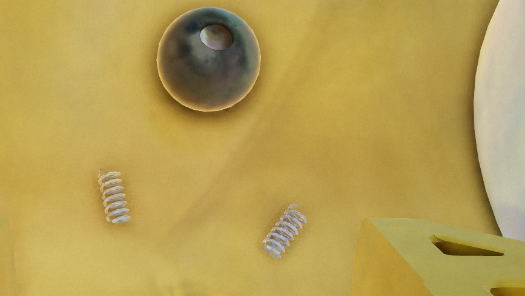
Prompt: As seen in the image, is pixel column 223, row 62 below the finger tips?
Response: no

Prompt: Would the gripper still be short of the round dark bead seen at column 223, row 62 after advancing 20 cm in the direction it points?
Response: no

